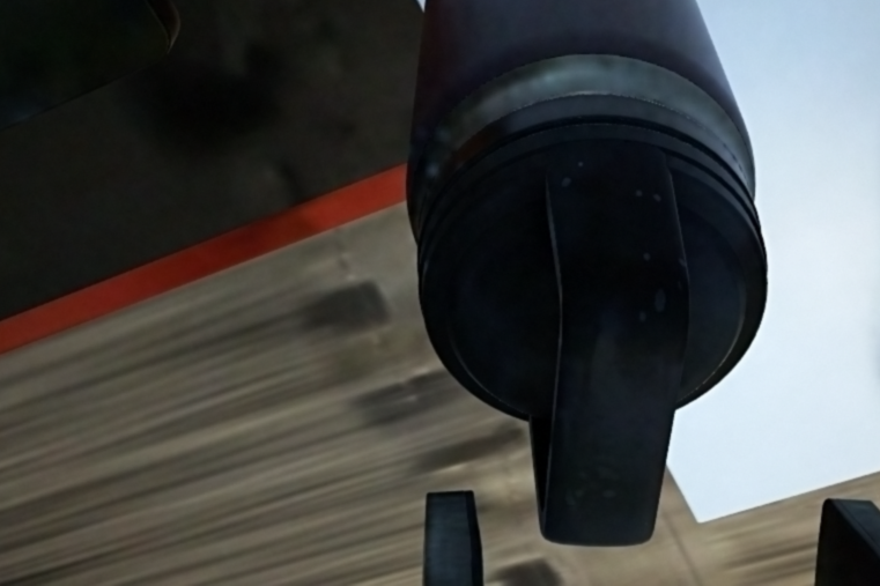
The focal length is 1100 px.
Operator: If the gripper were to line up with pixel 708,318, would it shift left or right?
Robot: right
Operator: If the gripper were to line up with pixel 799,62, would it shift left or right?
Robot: right
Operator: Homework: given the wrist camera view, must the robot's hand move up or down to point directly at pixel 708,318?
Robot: up
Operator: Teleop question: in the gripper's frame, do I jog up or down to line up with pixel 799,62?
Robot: up
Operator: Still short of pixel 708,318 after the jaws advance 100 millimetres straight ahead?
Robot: no
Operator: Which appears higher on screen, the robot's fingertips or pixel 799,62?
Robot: pixel 799,62
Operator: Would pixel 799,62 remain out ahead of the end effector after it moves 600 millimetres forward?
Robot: no
